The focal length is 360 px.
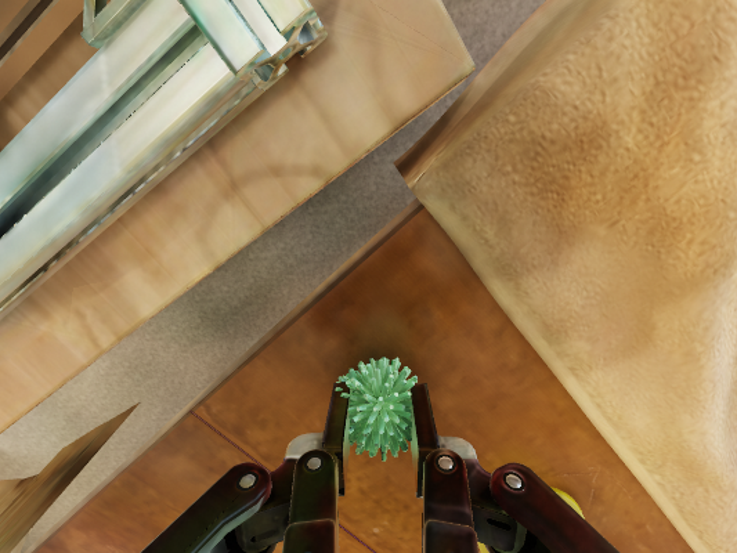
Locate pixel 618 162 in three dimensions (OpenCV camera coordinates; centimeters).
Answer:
(8.9, -4.1, 12.6)

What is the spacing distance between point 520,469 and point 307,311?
0.330 ft

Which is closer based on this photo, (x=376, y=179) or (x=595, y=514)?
(x=595, y=514)

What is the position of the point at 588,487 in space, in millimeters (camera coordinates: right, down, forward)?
(118, 112, 190)

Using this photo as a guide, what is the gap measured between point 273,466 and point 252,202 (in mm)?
140

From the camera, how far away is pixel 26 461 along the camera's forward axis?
47.96 inches

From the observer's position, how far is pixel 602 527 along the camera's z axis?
200mm

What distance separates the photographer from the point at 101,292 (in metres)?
0.215

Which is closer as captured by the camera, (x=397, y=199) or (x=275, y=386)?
(x=275, y=386)

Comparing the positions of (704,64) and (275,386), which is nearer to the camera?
(704,64)

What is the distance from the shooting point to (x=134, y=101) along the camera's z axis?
0.507 ft

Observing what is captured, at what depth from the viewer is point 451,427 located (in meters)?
0.181

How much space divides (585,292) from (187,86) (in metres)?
0.176

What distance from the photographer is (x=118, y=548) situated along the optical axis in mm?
221

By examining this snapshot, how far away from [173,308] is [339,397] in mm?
1007

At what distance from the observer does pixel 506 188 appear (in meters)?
0.132

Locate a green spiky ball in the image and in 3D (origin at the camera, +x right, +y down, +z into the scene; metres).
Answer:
(383, 415), at (0.006, 0.052, 0.135)

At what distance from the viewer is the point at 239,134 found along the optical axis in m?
0.181
